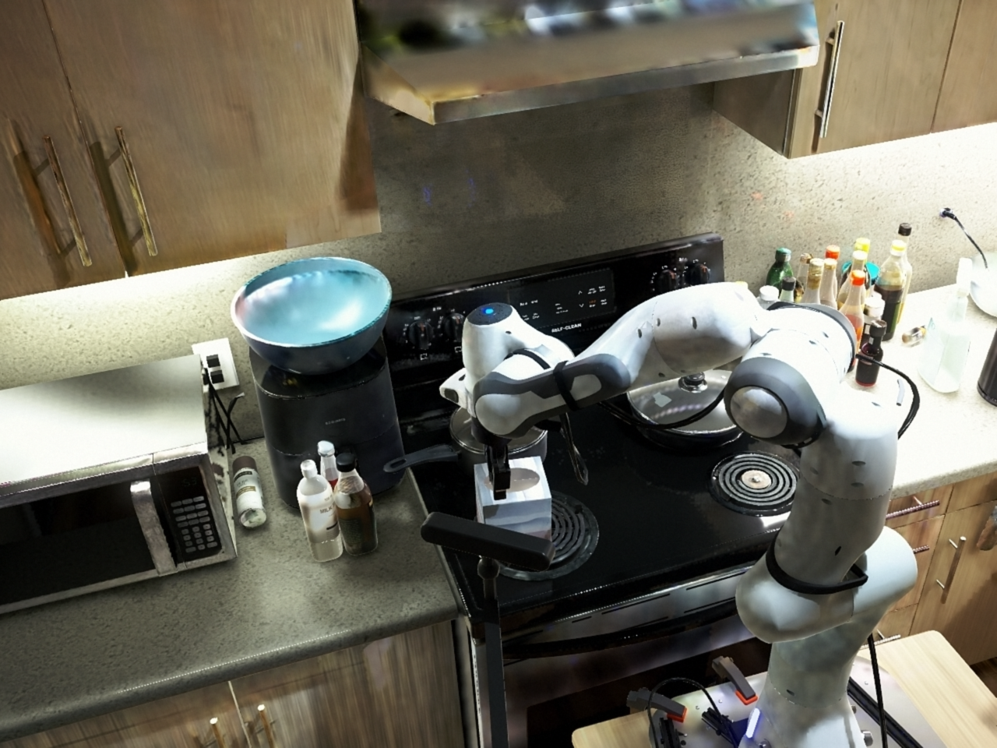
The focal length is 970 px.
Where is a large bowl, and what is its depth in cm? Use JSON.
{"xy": [323, 316], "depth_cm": 190.7}
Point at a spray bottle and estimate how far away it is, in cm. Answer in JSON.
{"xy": [952, 347], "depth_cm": 207.2}
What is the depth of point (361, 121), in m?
1.499
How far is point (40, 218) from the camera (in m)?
1.432
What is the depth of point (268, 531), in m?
1.879
